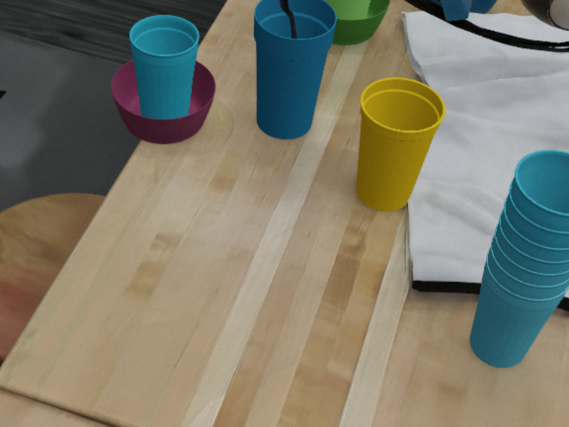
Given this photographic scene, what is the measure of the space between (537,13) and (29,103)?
2.051m

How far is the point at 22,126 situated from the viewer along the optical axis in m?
2.613

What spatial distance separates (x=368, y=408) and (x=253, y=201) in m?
0.278

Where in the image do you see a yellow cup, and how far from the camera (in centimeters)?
(387,107), 103.1 centimeters

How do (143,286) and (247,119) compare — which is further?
(247,119)

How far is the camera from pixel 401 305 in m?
0.964

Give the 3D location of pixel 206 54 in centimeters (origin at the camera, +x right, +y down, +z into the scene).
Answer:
(-9.8, -20.1, 122.0)

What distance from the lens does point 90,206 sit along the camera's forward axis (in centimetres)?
149.6

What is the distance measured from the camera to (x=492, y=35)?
3.092ft

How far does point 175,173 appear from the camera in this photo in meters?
1.067

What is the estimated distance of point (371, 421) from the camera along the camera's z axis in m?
0.868

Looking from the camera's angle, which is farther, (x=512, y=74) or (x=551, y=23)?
(x=512, y=74)

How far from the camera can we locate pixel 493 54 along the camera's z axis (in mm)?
1260

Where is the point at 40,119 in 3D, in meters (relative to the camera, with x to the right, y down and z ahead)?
(-0.675, -0.260, 2.640)

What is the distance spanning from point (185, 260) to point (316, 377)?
187 millimetres

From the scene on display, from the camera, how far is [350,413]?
87.2cm

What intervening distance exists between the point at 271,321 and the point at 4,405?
26.0 centimetres

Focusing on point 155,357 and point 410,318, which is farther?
point 410,318
